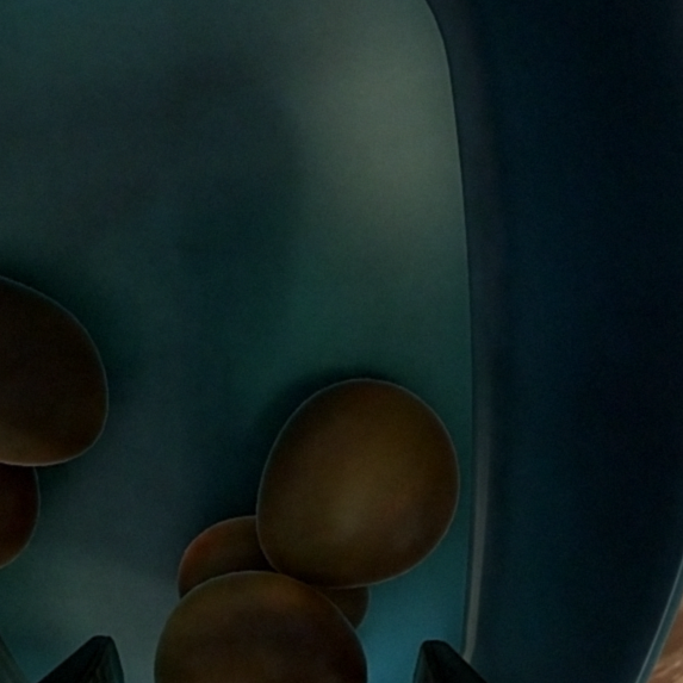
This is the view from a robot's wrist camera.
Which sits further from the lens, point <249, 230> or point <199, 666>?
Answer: point <249, 230>
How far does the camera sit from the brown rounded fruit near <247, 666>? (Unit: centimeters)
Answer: 7.1 cm
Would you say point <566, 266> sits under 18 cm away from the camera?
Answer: yes
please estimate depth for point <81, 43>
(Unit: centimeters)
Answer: 8.1 cm
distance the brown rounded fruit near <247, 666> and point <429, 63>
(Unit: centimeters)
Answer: 10.1 cm
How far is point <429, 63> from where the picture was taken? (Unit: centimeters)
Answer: 9.0 cm
